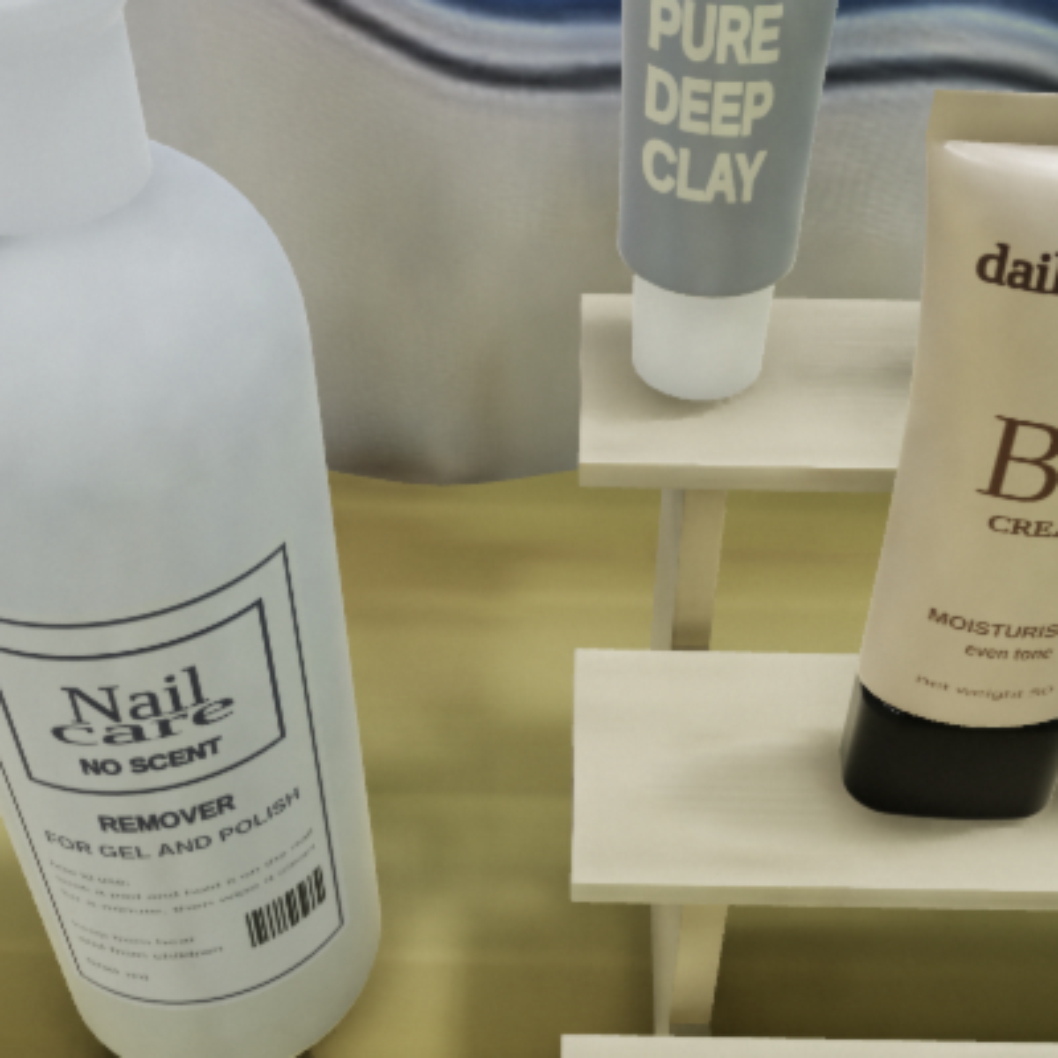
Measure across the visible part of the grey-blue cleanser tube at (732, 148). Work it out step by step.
Actual span ≈ 2.9 cm
Edge pixels: (621, 146), (811, 150)
Span in the image = √((811 − 621)² + (150 − 146)²) = 190 px
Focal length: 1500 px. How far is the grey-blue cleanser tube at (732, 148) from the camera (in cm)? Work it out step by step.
Distance = focal length × actual span ÷ span in the image = 1500 × 2.9 ÷ 190 = 22.9 cm
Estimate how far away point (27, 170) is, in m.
0.176
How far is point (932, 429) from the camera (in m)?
0.192
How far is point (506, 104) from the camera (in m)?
0.335
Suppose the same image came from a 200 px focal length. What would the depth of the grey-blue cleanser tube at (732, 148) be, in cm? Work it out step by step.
Distance = focal length × actual span ÷ span in the image = 200 × 2.9 ÷ 190 = 3.1 cm
